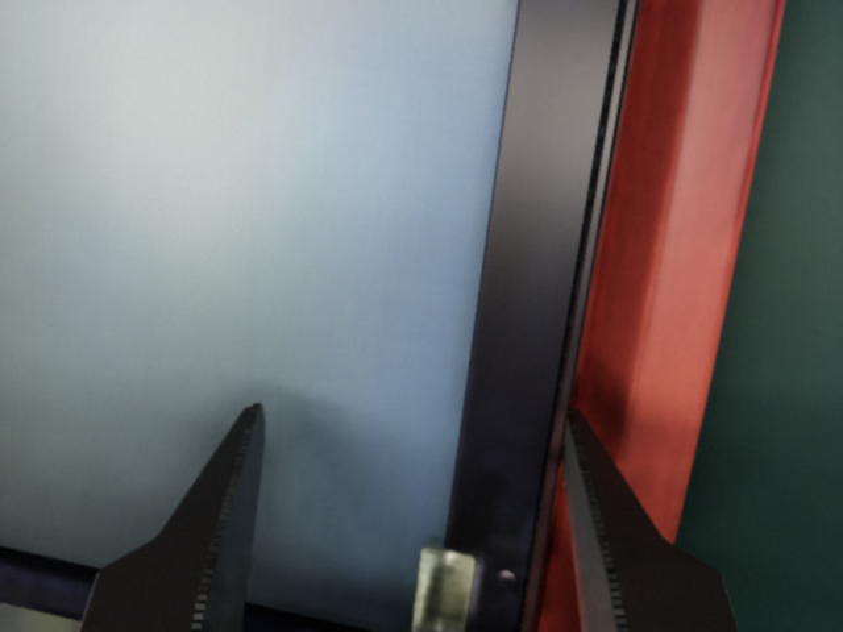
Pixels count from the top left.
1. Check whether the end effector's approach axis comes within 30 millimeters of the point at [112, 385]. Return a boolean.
false
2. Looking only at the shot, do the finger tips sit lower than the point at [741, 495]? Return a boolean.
False.
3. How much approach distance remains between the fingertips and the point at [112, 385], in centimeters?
1.2 centimeters in the pointing direction.
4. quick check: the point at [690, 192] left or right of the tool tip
Right, judging by the image.
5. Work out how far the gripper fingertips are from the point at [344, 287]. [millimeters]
About 22 millimeters.
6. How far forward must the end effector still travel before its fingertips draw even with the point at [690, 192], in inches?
Approximately 1.0 inches.
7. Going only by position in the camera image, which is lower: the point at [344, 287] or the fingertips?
The fingertips are lower in the camera image.
